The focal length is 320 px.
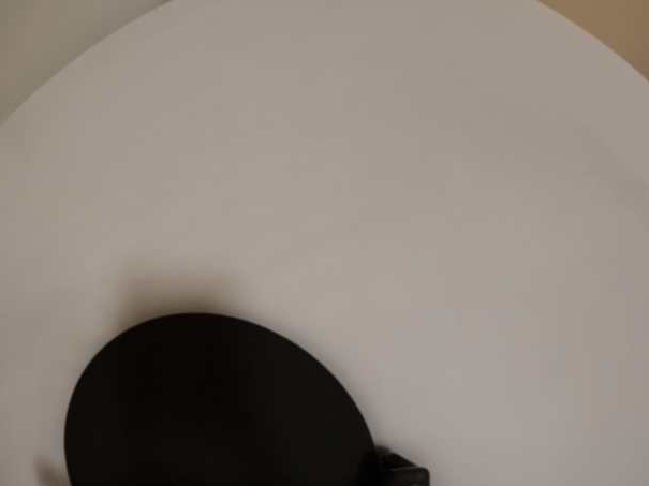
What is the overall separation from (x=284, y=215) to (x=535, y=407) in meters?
0.134

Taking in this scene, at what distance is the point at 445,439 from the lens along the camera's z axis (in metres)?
0.093

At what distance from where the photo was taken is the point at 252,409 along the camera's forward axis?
9.2cm

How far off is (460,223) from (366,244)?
0.046m

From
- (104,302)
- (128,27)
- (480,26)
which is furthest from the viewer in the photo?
(480,26)

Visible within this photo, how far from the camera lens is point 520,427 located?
0.094m

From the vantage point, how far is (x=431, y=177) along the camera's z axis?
0.467 feet

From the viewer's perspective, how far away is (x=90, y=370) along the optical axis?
91mm

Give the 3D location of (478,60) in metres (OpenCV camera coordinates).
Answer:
(0.123, -0.145, 0.201)

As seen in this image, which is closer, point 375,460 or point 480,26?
point 375,460

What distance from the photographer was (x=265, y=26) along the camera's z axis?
0.664ft

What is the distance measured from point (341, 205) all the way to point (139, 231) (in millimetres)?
89

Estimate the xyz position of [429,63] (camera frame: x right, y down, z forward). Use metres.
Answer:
(0.074, -0.126, 0.189)

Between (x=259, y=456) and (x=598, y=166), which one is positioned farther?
(x=598, y=166)

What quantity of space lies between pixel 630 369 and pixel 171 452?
8.48 inches

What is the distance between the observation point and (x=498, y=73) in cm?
19.6

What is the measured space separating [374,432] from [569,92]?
306mm

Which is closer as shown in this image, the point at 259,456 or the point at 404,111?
the point at 259,456

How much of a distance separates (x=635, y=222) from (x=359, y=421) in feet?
0.735

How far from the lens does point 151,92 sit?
0.536 feet

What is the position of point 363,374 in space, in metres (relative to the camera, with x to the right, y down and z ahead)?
(0.013, 0.046, 0.103)

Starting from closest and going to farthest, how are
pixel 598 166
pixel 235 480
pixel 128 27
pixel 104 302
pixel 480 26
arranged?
pixel 235 480
pixel 104 302
pixel 598 166
pixel 128 27
pixel 480 26

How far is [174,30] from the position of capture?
0.203 m
